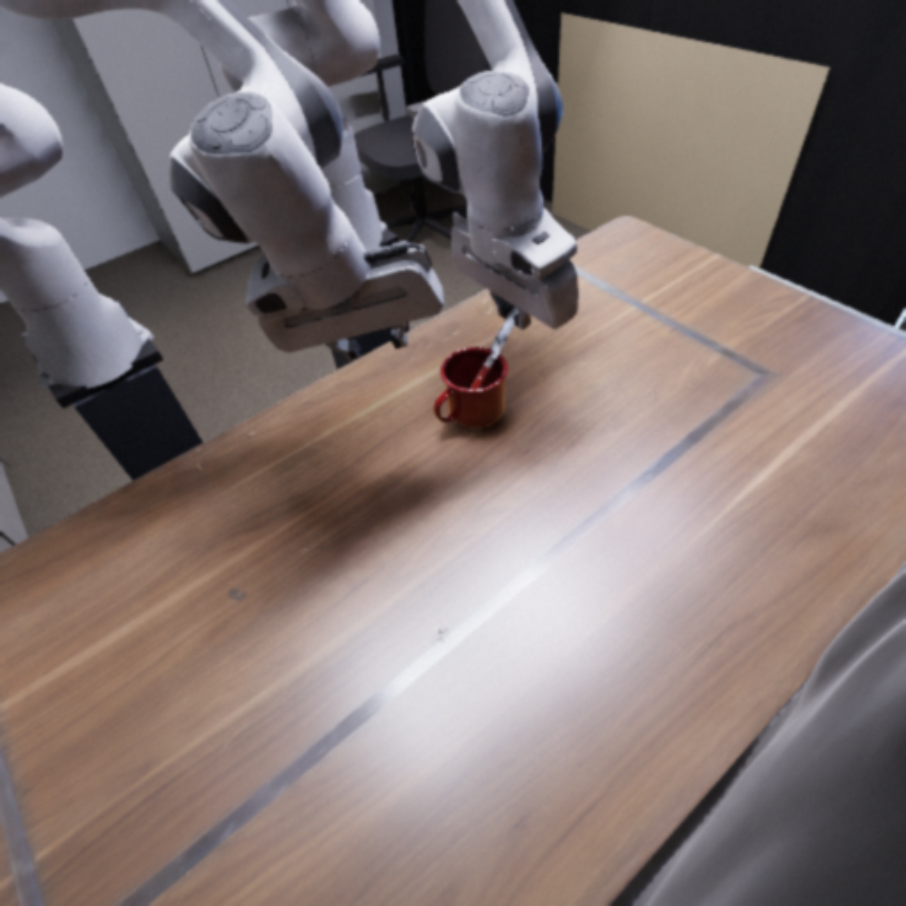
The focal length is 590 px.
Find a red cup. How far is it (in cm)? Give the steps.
Pixel: (489, 397)
Edges: (467, 426), (474, 347)
Span in pixels = sqrt((474 - 467)**2 + (426 - 347)**2) = 79 px
True span ~ 11.2 cm
Depth = focal length * true span / span in pixels = 590 * 11.2 / 79 = 83.6 cm
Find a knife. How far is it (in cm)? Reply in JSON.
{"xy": [483, 374], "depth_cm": 82.3}
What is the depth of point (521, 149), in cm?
59.4
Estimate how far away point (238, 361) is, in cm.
238.2
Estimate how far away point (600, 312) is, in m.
0.995
